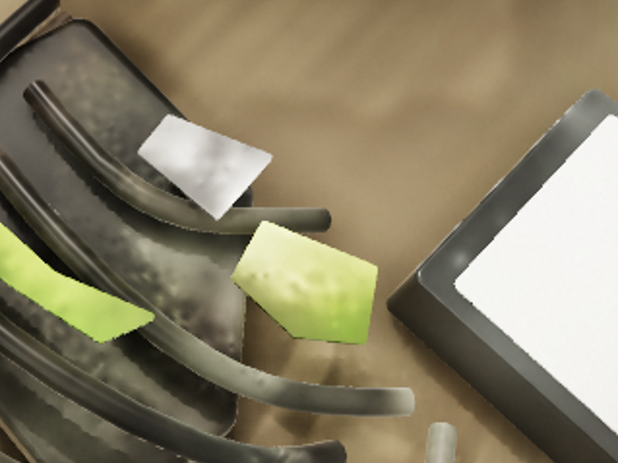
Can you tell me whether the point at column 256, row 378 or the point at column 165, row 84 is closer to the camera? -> point at column 256, row 378
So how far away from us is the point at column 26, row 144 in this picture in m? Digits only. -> 0.238
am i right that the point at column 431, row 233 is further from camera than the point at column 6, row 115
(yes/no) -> Yes.
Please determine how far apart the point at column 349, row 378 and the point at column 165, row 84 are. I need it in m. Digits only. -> 0.094
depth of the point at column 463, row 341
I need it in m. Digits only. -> 0.248
